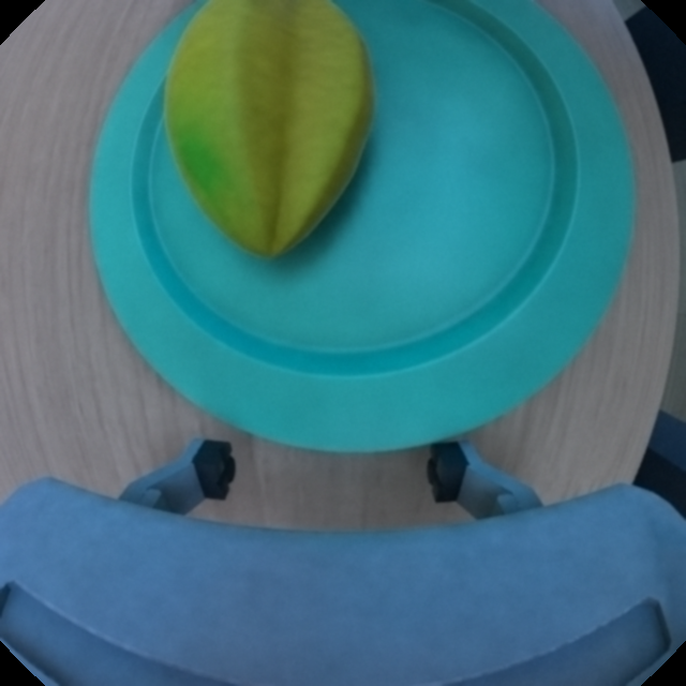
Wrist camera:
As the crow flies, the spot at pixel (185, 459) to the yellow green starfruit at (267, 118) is 10.6 centimetres.
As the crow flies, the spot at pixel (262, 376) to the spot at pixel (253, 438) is 4.6 centimetres.
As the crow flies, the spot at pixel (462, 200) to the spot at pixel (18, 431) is 32.3 centimetres.
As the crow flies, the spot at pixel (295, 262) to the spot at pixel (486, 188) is 7.6 centimetres.
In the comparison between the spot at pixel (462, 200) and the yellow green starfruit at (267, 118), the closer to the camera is the yellow green starfruit at (267, 118).
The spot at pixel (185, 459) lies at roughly 9.5 centimetres from the camera.
